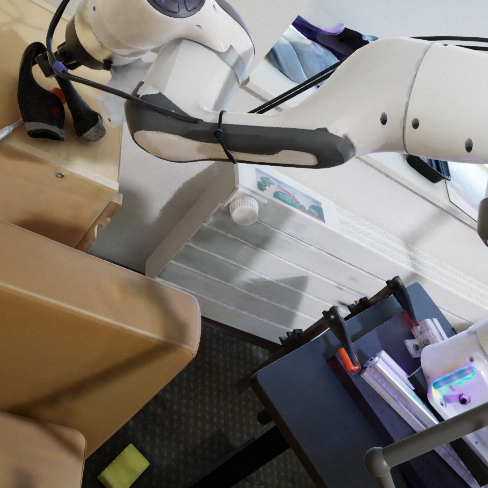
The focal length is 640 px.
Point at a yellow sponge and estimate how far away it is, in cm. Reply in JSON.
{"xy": [129, 462], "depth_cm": 149.4}
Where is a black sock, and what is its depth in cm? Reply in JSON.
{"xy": [35, 115], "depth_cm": 87.6}
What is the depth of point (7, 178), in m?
0.896
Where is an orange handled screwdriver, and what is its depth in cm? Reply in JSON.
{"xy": [7, 129], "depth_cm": 84.8}
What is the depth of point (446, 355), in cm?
100.5
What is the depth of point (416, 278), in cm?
171.3
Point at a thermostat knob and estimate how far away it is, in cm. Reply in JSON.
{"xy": [248, 206], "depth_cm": 140.5}
